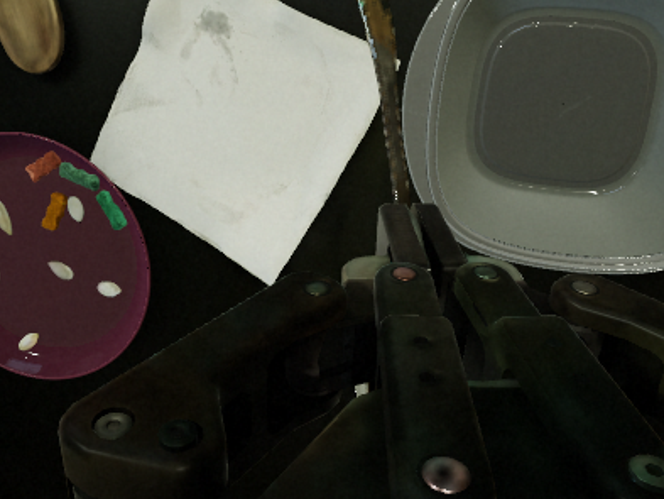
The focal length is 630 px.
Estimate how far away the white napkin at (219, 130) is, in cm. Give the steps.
True span ≈ 16.3 cm
Opposite edges: (172, 218), (288, 6)
Span in the image = √((288 − 172)² + (218 − 6)²) = 242 px
Distance = focal length × true span ÷ span in the image = 630 × 16.3 ÷ 242 = 42.4 cm
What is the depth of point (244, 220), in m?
0.427
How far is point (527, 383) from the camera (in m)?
0.096
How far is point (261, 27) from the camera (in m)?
0.400
